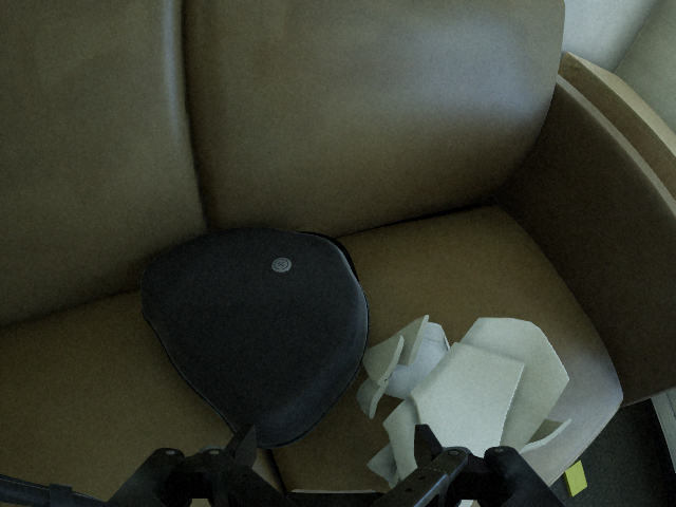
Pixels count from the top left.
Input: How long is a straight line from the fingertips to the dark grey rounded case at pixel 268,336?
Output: Around 13.3 centimeters.
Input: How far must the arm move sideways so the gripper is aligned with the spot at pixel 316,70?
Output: Left by 1.9 centimeters.
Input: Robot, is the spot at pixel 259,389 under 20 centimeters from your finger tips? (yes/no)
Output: Yes.
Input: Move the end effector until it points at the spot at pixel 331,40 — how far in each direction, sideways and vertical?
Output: Left by 0.5 centimeters / up by 31.0 centimeters.
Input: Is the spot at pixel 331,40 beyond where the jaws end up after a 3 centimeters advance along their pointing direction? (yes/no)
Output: Yes.
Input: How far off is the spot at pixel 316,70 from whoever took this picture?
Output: Around 28.2 centimeters.
